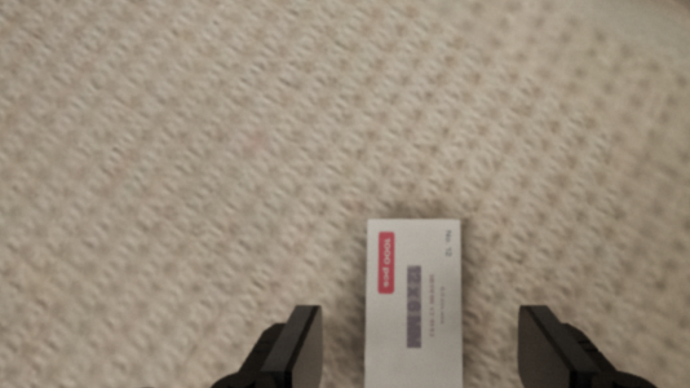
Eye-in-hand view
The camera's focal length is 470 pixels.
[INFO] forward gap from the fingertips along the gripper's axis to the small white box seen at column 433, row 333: 1.2 cm.
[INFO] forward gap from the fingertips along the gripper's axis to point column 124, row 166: 4.2 cm.
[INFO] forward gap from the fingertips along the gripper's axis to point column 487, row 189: 4.1 cm.
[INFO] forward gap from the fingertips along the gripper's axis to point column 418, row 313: 1.3 cm.
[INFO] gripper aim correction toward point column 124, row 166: Left by 10.5 cm, up by 4.5 cm.
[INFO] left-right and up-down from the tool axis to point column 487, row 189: Right by 2.6 cm, up by 3.7 cm.
